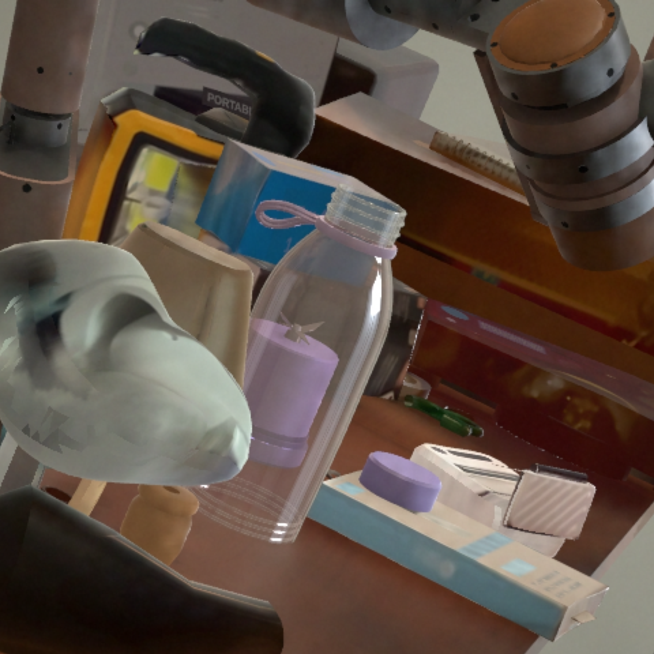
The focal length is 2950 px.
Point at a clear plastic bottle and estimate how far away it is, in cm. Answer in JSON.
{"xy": [339, 275], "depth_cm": 171.5}
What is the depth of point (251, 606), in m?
1.395
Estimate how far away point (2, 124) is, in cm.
159.7
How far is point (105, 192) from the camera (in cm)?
219.0
